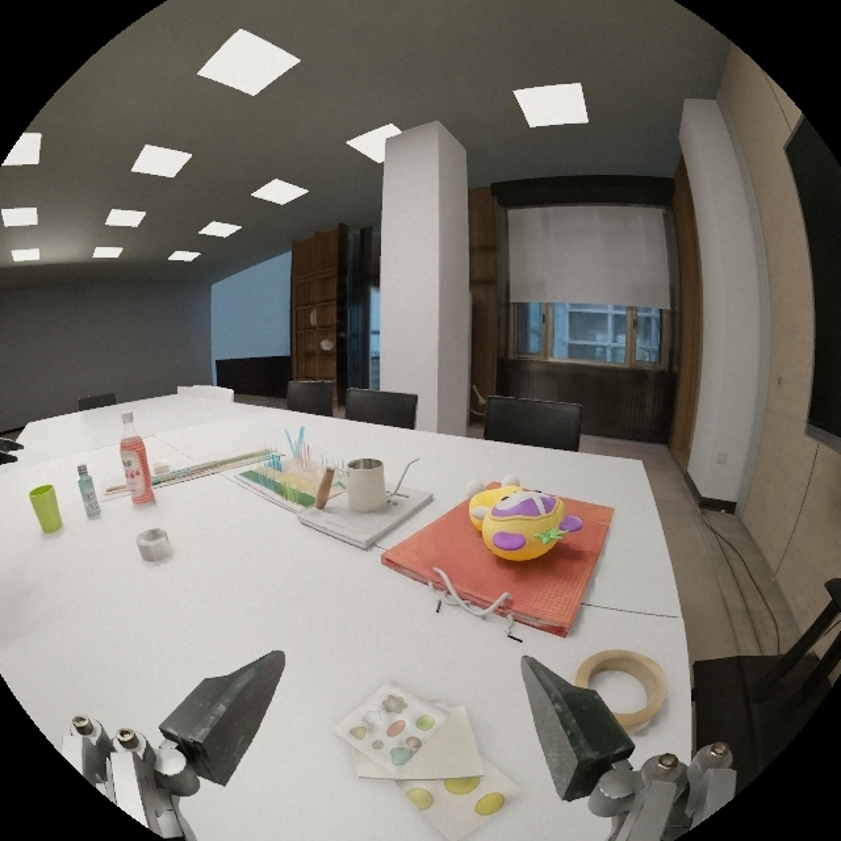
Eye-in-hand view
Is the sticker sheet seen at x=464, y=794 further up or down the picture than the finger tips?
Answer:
The sticker sheet seen at x=464, y=794 is further down in the picture.
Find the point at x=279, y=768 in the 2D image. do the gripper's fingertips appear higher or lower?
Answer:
In the 2D image, the gripper's fingertips appear higher than the point at x=279, y=768.
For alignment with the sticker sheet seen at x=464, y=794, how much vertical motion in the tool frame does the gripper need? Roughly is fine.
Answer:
The gripper's vertical error to the sticker sheet seen at x=464, y=794, expressed in its own frame, is 8 in down.
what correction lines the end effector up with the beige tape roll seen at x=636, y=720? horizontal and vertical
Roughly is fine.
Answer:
To aim the arm at the beige tape roll seen at x=636, y=720, jog it 8 in to the right and 7 in down.
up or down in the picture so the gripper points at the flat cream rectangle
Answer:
Aiming the end effector at the flat cream rectangle requires, in the camera image, a move down.
